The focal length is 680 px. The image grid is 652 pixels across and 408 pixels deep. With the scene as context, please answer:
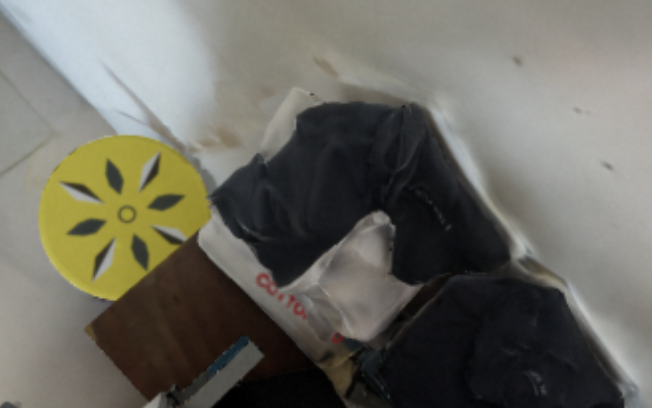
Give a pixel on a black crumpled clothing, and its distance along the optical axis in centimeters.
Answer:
(466, 355), 73.1 centimeters

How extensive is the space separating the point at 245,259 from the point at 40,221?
692mm

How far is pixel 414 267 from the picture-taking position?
66.9 cm

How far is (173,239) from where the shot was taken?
139.8 cm

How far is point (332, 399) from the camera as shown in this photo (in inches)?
33.95

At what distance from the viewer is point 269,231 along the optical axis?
2.157 feet

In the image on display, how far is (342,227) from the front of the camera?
64.5cm

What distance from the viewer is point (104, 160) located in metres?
1.387

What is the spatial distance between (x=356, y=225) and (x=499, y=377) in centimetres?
22.1

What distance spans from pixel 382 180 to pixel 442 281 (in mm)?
192

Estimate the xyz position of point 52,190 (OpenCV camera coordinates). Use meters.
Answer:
(-0.554, -0.028, 1.347)

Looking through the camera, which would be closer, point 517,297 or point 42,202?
point 517,297

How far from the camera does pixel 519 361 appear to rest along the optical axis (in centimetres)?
73.5

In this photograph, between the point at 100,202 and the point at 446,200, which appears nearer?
the point at 446,200

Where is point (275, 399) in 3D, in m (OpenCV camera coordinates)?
(-0.063, 0.242, 0.842)

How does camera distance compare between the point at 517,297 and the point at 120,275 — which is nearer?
the point at 517,297

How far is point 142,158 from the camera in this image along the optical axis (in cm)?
141.0

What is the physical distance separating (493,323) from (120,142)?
3.109 feet
